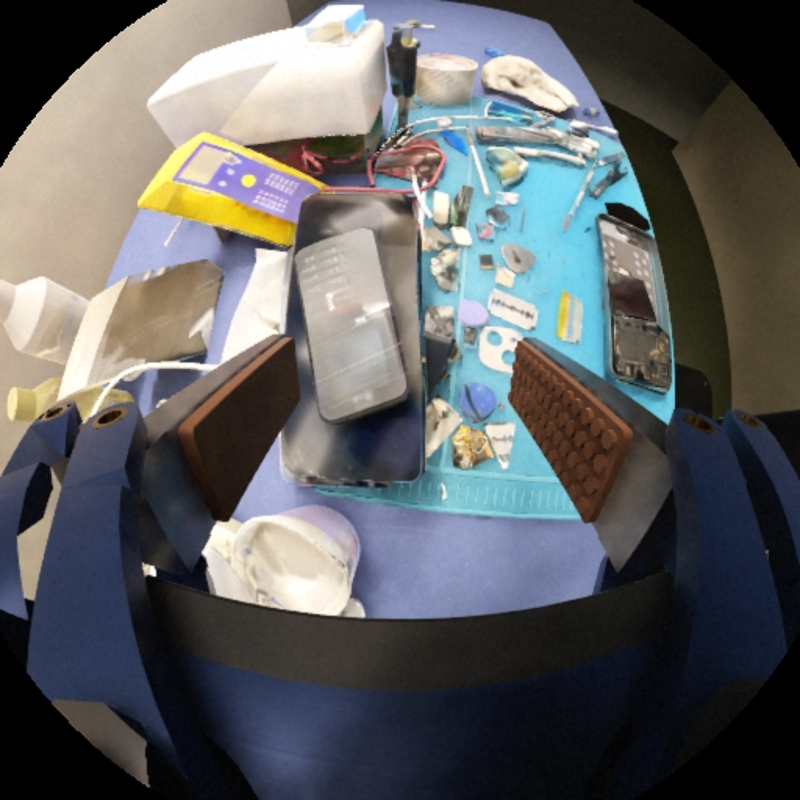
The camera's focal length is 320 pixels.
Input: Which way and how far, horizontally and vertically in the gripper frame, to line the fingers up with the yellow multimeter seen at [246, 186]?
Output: left 0.117 metres, then up 0.098 metres
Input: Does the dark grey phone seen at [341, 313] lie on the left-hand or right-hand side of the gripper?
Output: left
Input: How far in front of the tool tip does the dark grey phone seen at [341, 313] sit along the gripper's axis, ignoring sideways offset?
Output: about 0.064 metres
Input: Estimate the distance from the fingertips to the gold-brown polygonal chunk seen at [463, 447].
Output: about 0.131 metres
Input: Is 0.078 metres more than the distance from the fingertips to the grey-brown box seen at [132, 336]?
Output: no
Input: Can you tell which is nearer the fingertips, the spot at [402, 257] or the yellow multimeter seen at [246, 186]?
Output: the spot at [402, 257]
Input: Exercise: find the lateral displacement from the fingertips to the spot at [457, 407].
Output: right 0.039 metres
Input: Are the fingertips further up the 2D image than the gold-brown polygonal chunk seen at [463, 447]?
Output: yes
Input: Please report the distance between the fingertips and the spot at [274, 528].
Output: about 0.128 metres
